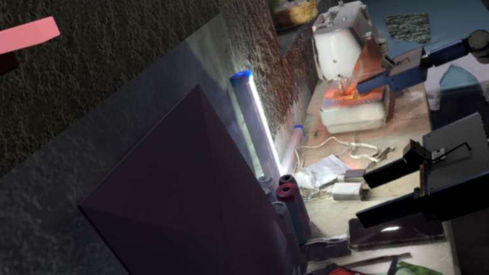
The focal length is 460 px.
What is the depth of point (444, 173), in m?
0.565
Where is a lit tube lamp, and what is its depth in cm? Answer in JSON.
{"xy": [253, 111], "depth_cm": 94.4}
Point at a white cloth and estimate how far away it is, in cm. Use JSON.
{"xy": [316, 170], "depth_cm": 113.5}
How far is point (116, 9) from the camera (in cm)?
60.9
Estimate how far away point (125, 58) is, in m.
0.615
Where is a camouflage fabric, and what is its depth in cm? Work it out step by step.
Pixel: (418, 23)
Opposite edges: (388, 30), (429, 27)
Apparent size = sqrt((429 - 388)^2 + (30 - 27)^2) = 41 px
Physical size ≈ 21.9 cm
Distance from the camera = focal length * physical size / apparent size = 460 * 21.9 / 41 = 245.7 cm
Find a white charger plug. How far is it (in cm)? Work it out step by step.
Pixel: (341, 192)
Opposite edges: (326, 191), (368, 191)
Apparent size = 368 - 326 = 42 px
Physical size ≈ 8.9 cm
Distance from the camera = focal length * physical size / apparent size = 460 * 8.9 / 42 = 97.5 cm
